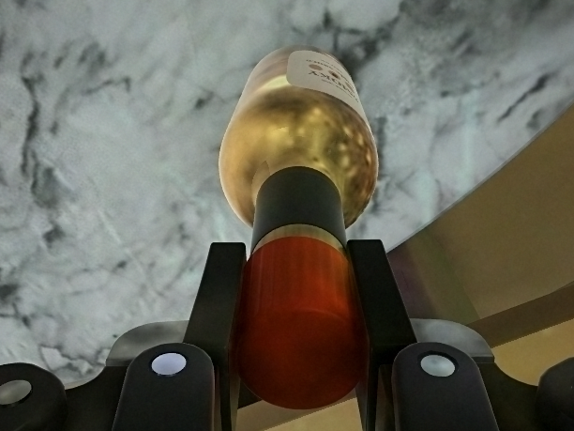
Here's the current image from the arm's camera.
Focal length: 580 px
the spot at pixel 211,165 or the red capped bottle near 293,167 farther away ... the spot at pixel 211,165
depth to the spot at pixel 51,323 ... 35.0 centimetres
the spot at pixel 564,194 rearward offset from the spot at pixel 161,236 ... 80.2 centimetres
